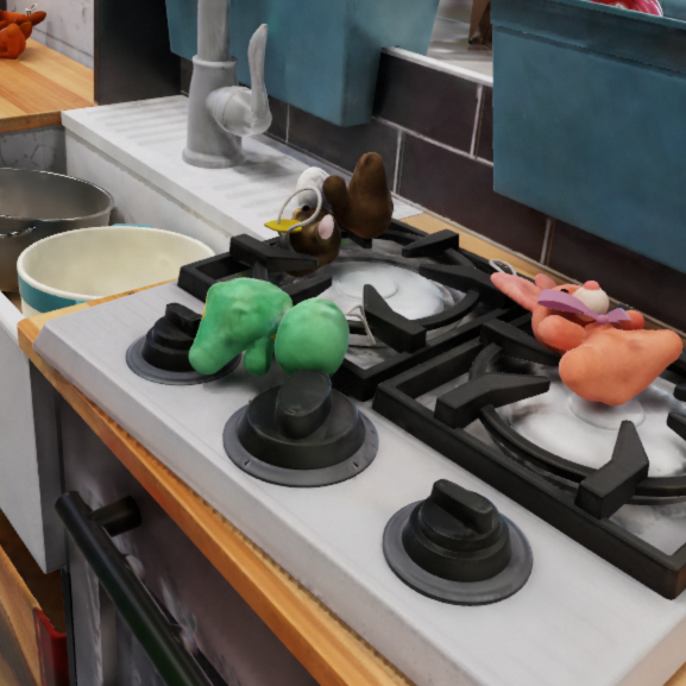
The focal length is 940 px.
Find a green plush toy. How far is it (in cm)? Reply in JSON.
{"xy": [320, 322], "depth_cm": 37.6}
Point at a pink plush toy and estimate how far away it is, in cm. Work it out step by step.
Location: (578, 313)
Edges: (491, 277), (653, 381)
Apparent size = sqrt((653 - 491)^2 + (381 - 277)^2) = 193 px
True size ≈ 8.4 cm
Depth = focal length * true size / apparent size = 940 * 8.4 / 193 = 40.9 cm
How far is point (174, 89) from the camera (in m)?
0.853
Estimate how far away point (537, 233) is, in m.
0.556
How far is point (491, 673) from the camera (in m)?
0.268
